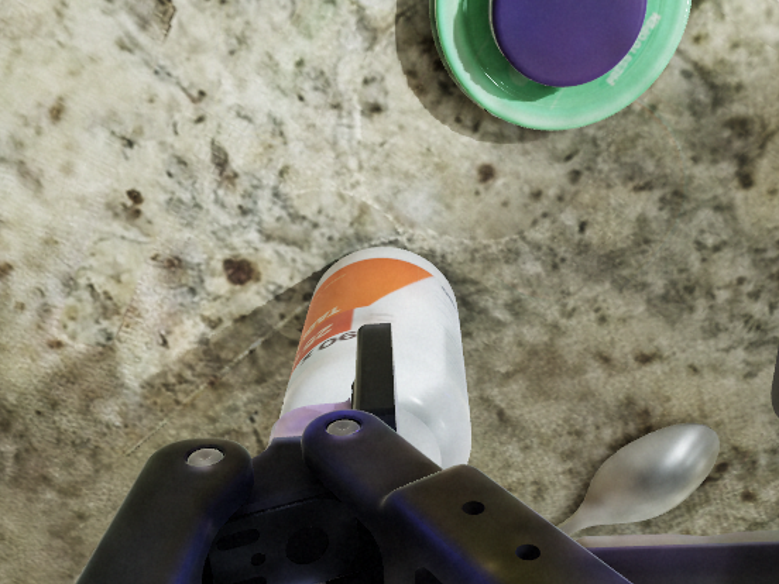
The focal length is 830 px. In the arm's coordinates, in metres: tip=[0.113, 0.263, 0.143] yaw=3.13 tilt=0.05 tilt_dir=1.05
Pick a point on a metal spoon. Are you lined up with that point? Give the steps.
Metal spoon: at (638, 494)
Where the gripper would land: (514, 187)
Offset right in the image ≈ 0.046 m
Offset up in the image ≈ -0.113 m
Image right, in the arm's axes = (cos(yaw), sin(yaw)) = (cos(3.13), sin(3.13)) = (-1.000, 0.012)
Image up, in the arm's axes = (-sin(yaw), cos(yaw)) = (-0.012, -1.000)
Move = offset right * image right + offset up * image up = 0.046 * (-1.000, 0.012) + (-0.113) * (-0.012, -1.000) = (-0.045, 0.114) m
Target = tip + move = (0.113, 0.263) + (-0.045, 0.114) = (0.068, 0.377) m
Length of the move = sqrt((-0.045)^2 + 0.114^2) = 0.123 m
Lined up (within 0.02 m)? 0.123 >= 0.02, so no
